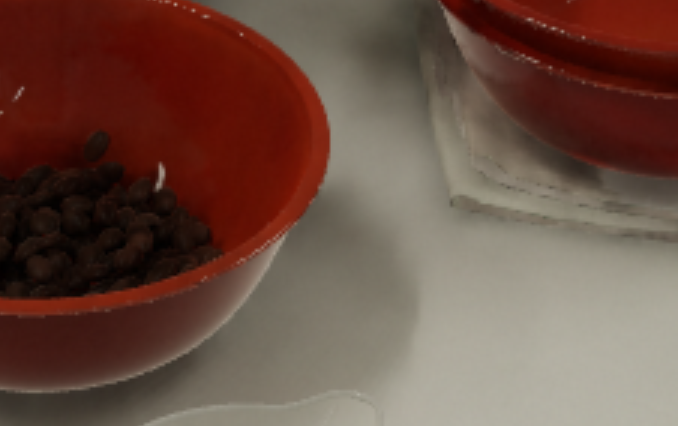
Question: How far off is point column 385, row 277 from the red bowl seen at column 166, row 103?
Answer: 3.3 in

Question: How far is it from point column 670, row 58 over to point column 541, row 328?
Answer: 3.3 in

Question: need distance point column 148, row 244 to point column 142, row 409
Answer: 2.3 in

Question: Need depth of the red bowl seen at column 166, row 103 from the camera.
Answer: 44.8 in

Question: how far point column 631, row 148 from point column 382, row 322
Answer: 3.6 in

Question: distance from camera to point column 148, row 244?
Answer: 43.5 in

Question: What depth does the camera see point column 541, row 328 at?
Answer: 43.4 in

